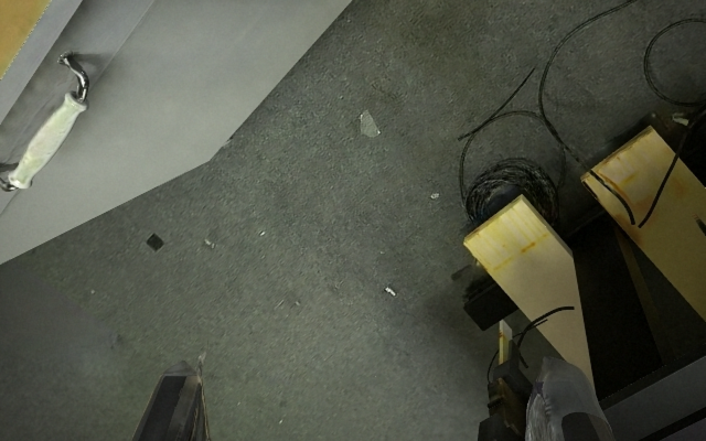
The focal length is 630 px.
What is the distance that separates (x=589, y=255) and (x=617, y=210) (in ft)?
0.32

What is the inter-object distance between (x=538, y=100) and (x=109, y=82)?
80.9cm

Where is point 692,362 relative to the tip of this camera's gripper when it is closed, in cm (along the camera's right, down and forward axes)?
(26.8, 7.9, 36.9)

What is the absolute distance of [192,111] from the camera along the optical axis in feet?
2.88

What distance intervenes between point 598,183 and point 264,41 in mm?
601

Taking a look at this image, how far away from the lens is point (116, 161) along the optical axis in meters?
0.79

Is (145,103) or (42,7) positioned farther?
(145,103)

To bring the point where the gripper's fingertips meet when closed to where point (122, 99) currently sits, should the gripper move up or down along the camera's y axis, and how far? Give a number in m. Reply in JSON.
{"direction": "up", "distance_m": 0.157}

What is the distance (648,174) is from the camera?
104.1 cm

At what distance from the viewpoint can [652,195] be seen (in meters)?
1.05

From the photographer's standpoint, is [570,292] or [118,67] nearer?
[118,67]

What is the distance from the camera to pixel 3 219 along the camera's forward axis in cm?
65.2

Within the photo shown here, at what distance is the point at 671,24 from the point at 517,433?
0.81 meters

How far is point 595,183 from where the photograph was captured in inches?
42.02

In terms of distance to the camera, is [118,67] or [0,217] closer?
[118,67]

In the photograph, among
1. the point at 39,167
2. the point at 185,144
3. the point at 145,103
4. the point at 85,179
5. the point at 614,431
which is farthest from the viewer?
the point at 185,144

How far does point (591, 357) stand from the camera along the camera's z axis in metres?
0.78

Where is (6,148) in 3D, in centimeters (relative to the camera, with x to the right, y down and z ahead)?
(-28.5, -5.9, 51.9)

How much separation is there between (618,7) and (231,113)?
688mm

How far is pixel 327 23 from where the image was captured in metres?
1.08

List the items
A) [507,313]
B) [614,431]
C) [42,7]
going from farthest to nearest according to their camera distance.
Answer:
[507,313] → [614,431] → [42,7]

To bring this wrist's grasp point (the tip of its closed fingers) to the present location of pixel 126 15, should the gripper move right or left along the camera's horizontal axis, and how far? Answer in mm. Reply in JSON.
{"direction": "left", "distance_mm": 181}

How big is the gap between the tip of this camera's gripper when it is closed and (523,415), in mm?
550

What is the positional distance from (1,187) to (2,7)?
0.20 meters

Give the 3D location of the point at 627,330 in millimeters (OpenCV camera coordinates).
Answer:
(335, 134, 772)

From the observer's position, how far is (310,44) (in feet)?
3.66

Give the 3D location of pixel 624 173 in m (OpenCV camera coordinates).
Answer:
(0.452, -0.078, 1.050)
